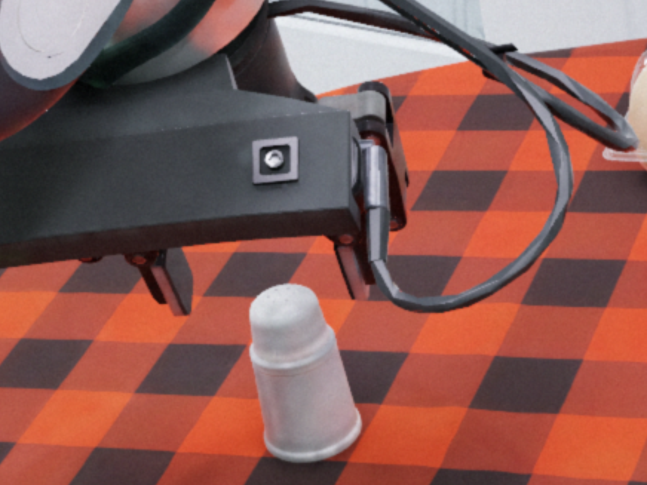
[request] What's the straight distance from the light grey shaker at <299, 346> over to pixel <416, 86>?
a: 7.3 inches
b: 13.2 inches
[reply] b: 13.2 inches
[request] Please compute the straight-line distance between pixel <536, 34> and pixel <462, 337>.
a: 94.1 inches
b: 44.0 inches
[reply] b: 44.0 inches
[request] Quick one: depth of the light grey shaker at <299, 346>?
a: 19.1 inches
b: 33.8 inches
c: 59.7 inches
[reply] b: 33.8 inches
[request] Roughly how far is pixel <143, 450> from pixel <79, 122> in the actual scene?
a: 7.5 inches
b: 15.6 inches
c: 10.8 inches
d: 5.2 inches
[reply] c: 10.8 inches
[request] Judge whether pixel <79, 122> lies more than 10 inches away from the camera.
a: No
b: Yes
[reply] b: Yes
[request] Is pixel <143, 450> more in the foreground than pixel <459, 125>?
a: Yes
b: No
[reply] a: Yes
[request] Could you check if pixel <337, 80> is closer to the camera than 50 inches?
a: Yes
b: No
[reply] b: No
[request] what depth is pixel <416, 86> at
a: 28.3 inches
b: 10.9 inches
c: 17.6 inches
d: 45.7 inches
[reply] d: 45.7 inches
